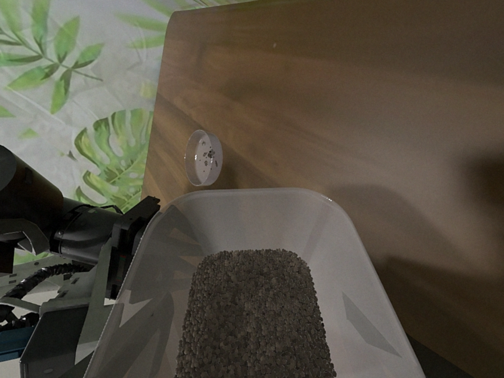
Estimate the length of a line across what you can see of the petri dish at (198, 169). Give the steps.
Physical span ≈ 9.0 cm
Edges: (203, 130), (203, 185)
Span in the image = 185 − 130 = 55 px
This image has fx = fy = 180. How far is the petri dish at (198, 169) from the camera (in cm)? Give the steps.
Depth = focal length × physical span ÷ span in the image = 180 × 9.0 ÷ 55 = 29.5 cm
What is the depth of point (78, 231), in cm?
17.8
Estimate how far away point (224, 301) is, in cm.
10.8
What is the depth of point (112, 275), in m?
0.182
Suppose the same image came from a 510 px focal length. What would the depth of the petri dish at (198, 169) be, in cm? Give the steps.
Depth = focal length × physical span ÷ span in the image = 510 × 9.0 ÷ 55 = 83.5 cm
